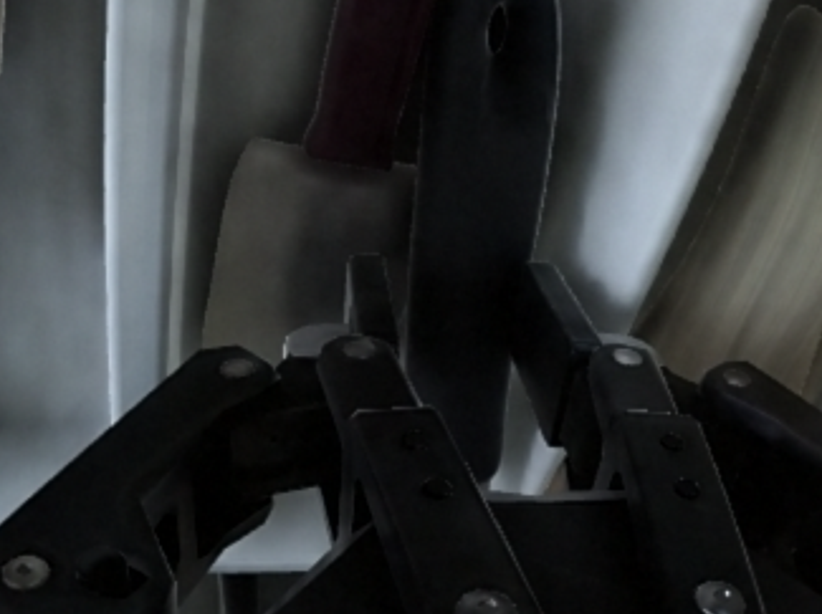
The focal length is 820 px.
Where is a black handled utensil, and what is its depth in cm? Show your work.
Position in the image: (461, 231)
Endpoints: (415, 197), (541, 209)
Size in the image = √((541 − 415)² + (209 − 197)²) = 127 px
True size ≈ 2.6 cm
Distance = focal length × true size / size in the image = 820 × 2.6 / 127 = 16.8 cm
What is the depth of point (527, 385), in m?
0.16
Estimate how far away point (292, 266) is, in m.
0.18
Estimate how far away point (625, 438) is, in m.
0.10
